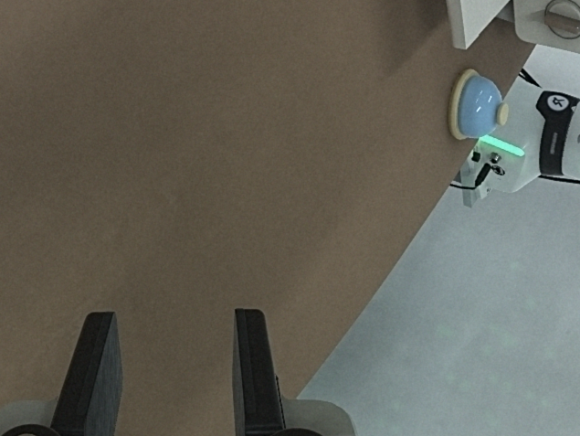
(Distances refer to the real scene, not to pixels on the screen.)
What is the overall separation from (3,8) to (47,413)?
0.143 m

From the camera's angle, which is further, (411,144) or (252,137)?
(411,144)

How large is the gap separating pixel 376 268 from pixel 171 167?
239mm

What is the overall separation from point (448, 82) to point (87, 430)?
0.421 metres

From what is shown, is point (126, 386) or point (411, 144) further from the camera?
point (411, 144)

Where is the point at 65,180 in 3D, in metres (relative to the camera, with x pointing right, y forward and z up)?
(-0.088, 0.193, 0.016)

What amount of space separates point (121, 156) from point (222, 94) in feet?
0.199

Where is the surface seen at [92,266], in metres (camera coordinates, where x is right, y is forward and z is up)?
(-0.085, 0.215, -0.020)

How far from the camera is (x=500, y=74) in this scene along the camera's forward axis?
525mm

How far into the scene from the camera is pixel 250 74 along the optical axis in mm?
255

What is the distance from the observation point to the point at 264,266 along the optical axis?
310mm

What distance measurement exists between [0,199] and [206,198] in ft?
0.349

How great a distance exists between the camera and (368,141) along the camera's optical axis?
0.358 metres

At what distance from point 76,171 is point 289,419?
15.1 centimetres

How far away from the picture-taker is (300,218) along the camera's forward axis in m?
0.323

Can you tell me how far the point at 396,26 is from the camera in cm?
34.4

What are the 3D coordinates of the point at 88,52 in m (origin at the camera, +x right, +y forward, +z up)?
(-0.075, 0.185, 0.066)

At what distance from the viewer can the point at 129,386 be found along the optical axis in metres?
0.252

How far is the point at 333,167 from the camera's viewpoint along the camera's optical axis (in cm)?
33.4

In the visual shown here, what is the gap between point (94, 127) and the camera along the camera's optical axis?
0.197m
